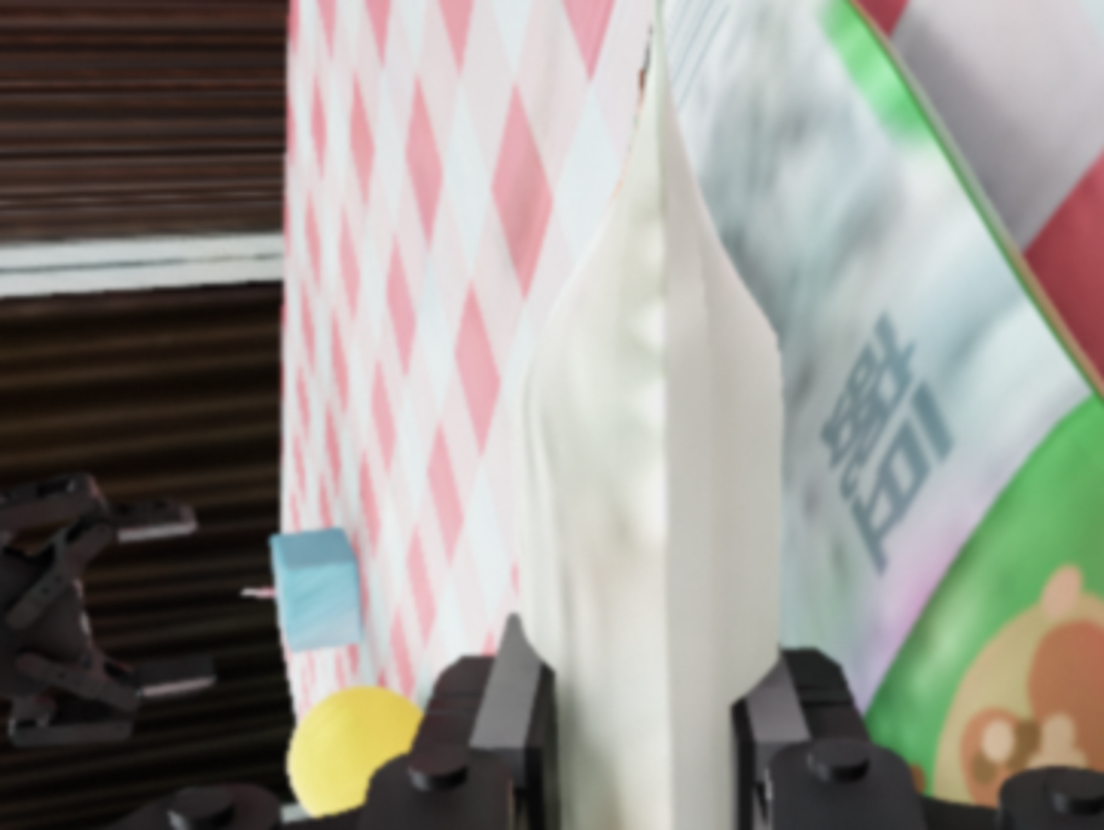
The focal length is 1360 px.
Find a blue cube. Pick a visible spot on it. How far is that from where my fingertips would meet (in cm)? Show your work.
Where the fingertips would meet: pixel (641, 713), depth ≈ 15.4 cm
Blue cube: pixel (312, 599), depth ≈ 71.8 cm
Forward = object depth - fingertip depth = 71.8 - 15.4 = 56.4 cm
Right of the fingertips ≈ -17.4 cm
Down from the fingertips ≈ 0.8 cm
Straight-line distance = √(forward² + right² + down²) = √(56.4² + (-17.4)² + 0.8²) = 59.0 cm
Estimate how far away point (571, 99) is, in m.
0.305
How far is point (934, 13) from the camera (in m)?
0.172
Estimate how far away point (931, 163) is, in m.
0.158
